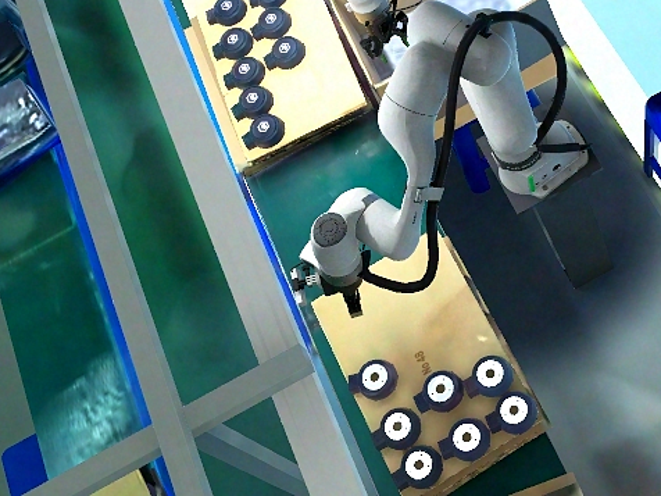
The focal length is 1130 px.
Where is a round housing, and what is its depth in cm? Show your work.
Location: (386, 431)
Edges: (377, 450), (415, 413)
Size in the image = √((415 - 377)² + (450 - 413)²) = 53 px
Actual size ≈ 11.7 cm
Depth = focal length · actual size / size in the image = 1130 · 11.7 / 53 = 249.5 cm
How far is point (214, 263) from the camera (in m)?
2.93
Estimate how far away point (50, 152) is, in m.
3.22
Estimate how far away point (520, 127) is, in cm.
241.8
